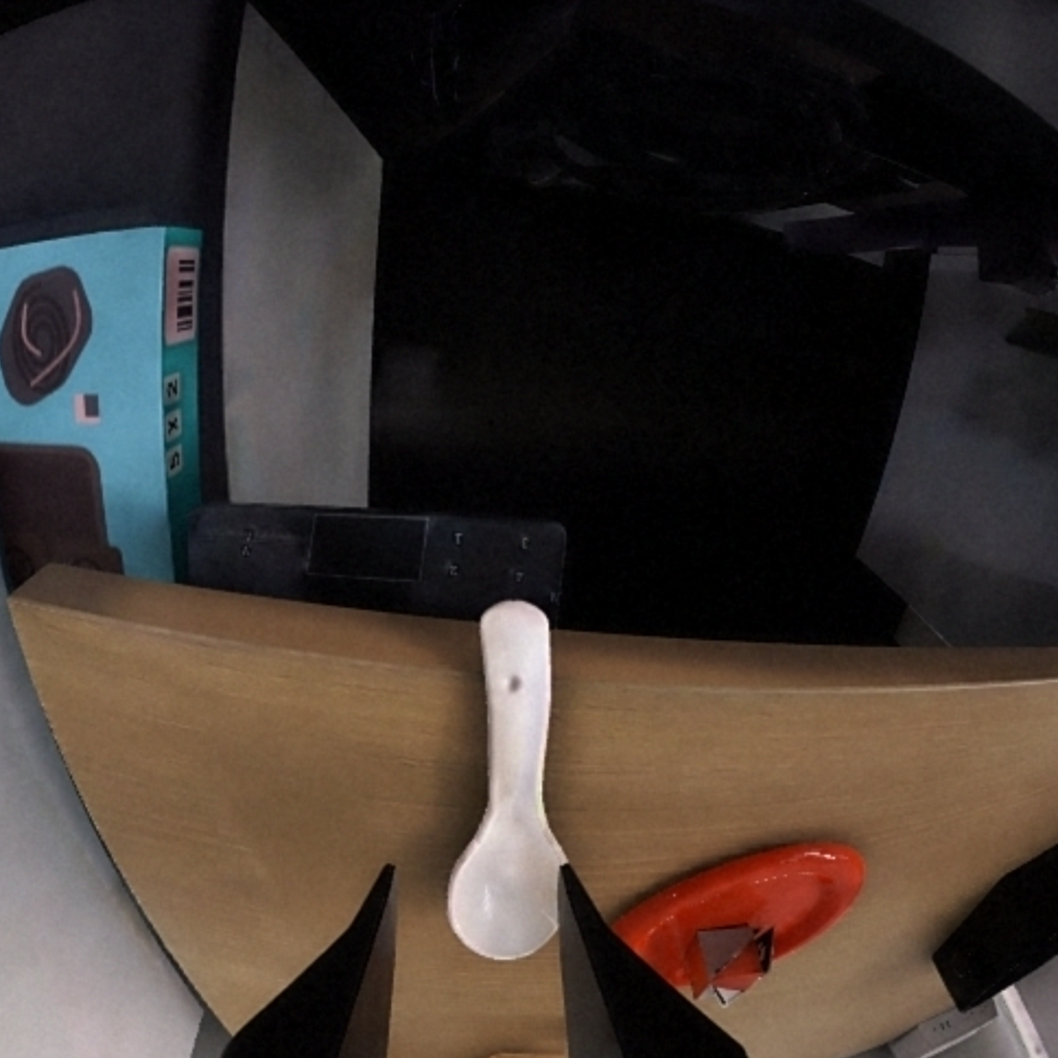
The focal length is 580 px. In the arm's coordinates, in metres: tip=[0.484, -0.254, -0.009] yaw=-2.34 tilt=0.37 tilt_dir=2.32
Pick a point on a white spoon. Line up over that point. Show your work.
White spoon: at (486, 910)
Going straight down, the gripper lands at: (479, 780)
Error right in the image ≈ 0.003 m
Error up in the image ≈ -0.059 m
Image right, in the arm's axes = (cos(yaw), sin(yaw)) = (cos(-2.34), sin(-2.34)) = (-0.696, -0.718)
Image up, in the arm's axes = (-sin(yaw), cos(yaw)) = (0.718, -0.696)
Move = error right × image right + error up × image up = 0.003 × (-0.696, -0.718) + (-0.059) × (0.718, -0.696) = (-0.044, 0.039) m
New position = tip + move = (0.484, -0.254) + (-0.044, 0.039) = (0.440, -0.215) m
Distance to move = √((-0.044)² + 0.039²) = 0.059 m
Already lined up (within 0.02 m)? 0.059 ≥ 0.02, so no
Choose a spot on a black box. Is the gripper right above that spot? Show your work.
Black box: at (1008, 912)
Going straight down, the gripper lands at: (479, 780)
Error right in the image ≈ 0.375 m
Error up in the image ≈ -0.190 m
Image right, in the arm's axes = (cos(yaw), sin(yaw)) = (cos(-2.34), sin(-2.34)) = (-0.696, -0.718)
Image up, in the arm's axes = (-sin(yaw), cos(yaw)) = (0.718, -0.696)
Move = error right × image right + error up × image up = 0.375 × (-0.696, -0.718) + (-0.190) × (0.718, -0.696) = (-0.397, -0.137) m
New position = tip + move = (0.484, -0.254) + (-0.397, -0.137) = (0.087, -0.391) m
Distance to move = √((-0.397)² + (-0.137)²) = 0.420 m
Lined up (within 0.02 m)? 0.420 ≥ 0.02, so no
